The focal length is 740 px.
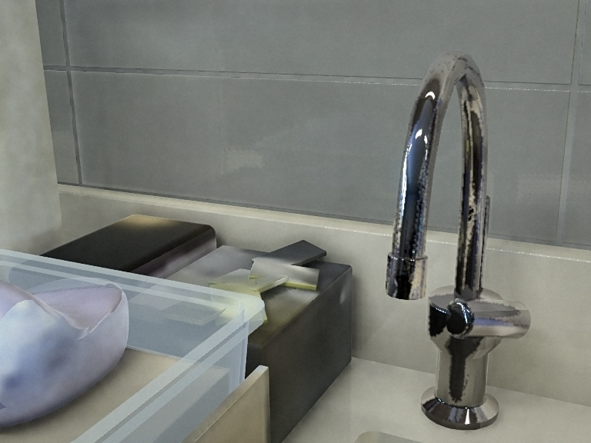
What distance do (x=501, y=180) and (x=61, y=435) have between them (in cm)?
31.0

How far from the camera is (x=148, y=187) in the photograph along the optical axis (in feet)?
2.033

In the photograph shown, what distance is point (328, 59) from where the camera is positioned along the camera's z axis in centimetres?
51.8

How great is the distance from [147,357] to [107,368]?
2.8 cm

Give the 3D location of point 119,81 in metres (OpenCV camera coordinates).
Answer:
(-0.143, -0.114, 0.602)

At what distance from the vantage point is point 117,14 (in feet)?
1.919

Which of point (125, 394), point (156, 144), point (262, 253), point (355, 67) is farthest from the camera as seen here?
point (156, 144)

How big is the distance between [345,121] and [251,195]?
10.1cm

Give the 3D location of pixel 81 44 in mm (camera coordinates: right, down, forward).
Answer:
(-175, -145, 608)

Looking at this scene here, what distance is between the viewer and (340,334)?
1.693 feet

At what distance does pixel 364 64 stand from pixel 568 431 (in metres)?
0.271

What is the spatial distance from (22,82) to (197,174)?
0.151 m

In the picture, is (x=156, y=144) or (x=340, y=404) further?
(x=156, y=144)

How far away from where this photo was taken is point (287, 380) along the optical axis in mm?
444

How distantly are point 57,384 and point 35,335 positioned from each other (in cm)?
3.2

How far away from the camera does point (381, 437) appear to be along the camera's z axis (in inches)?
18.19

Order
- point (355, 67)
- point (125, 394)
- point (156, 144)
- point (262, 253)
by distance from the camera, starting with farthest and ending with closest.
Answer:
point (156, 144), point (262, 253), point (355, 67), point (125, 394)

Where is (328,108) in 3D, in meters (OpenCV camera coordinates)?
(0.024, -0.080, 0.528)

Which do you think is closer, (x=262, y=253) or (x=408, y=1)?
(x=408, y=1)

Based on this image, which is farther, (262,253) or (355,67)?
(262,253)

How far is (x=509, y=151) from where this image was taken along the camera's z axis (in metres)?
0.482

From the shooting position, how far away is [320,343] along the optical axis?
1.589ft

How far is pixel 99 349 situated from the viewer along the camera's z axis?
0.381 meters
